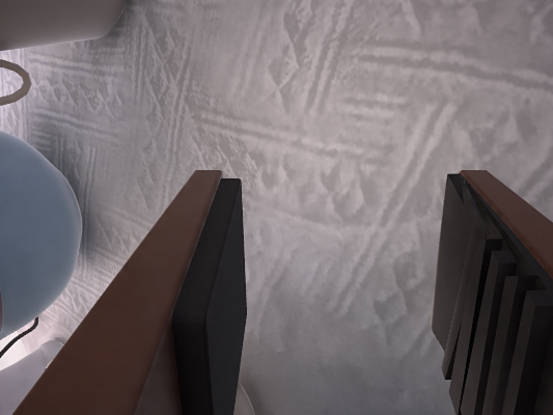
> From the camera's point of view, which is nearer: point [32, 230] or point [229, 247]?
Point [229, 247].
> distance camera the light blue bowl seen at [20, 234]
Give it in cm.
25.3cm.
> What's the distance from my viewpoint to point [21, 300] in cm?
26.2cm.
> closer one? point [234, 383] / point [109, 402]
Point [109, 402].
> What is the distance between the camera and point [87, 34] in cm?
22.6cm.
> Between point [32, 230] and point [87, 34], how far is it in cm?
10.1cm.
> Is point [436, 280] less than 10cm out from the lens?
Yes.
> What distance separates the light blue bowl seen at [20, 234] from point [21, 300] in cm?
3.5cm.
